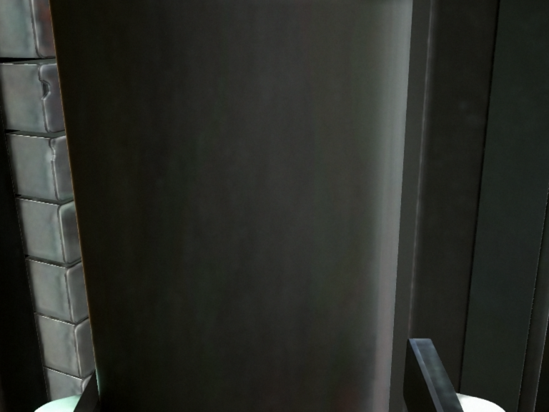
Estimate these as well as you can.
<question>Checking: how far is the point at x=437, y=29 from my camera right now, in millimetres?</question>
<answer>407</answer>
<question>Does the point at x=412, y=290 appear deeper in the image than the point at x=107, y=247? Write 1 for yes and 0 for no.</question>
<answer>1</answer>
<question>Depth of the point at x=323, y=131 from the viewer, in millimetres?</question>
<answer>136</answer>
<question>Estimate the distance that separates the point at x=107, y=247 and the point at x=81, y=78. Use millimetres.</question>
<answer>38</answer>
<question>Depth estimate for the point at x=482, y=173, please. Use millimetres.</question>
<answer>415</answer>
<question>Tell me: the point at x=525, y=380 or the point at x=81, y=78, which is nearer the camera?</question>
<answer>point at x=81, y=78</answer>
